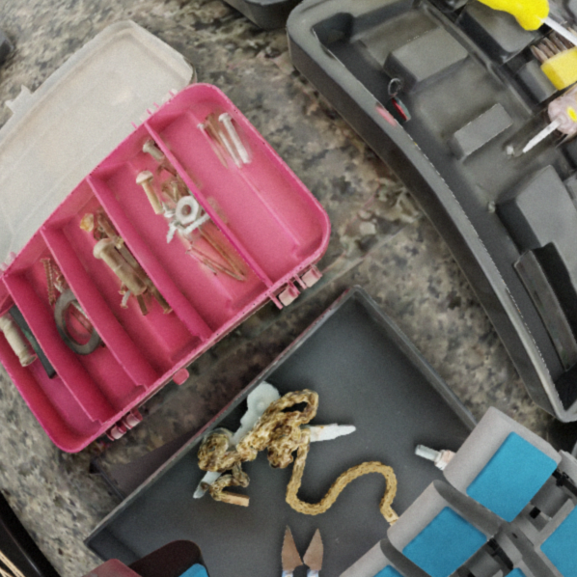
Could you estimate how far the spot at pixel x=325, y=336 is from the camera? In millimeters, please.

Roughly 182 millimeters.

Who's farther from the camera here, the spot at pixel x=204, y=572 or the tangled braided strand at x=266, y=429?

The tangled braided strand at x=266, y=429.

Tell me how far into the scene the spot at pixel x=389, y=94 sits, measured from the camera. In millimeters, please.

Roughly 168 millimeters.

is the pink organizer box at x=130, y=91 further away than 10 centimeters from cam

Yep.

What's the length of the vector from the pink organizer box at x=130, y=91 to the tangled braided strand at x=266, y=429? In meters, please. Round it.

Roughly 0.20 meters.

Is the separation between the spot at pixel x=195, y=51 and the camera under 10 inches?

Yep.

